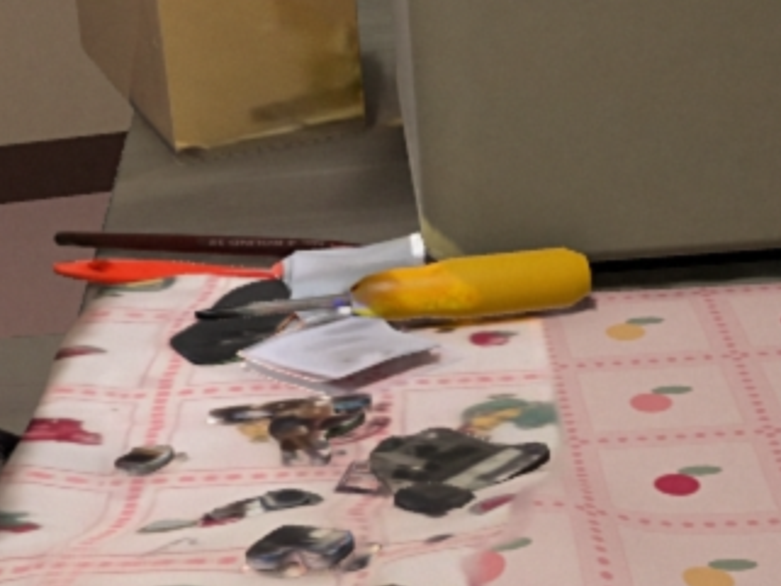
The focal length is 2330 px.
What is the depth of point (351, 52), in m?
1.197
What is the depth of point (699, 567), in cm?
72.7
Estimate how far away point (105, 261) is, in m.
1.043
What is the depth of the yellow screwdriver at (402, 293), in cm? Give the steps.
Physical size ≈ 15.9 cm
Endpoints: (195, 316), (590, 274)
Apparent size = √((590 − 195)² + (316 − 274)²) = 397 px
Depth = focal length × physical size / apparent size = 2330 × 15.9 / 397 = 93.3 cm
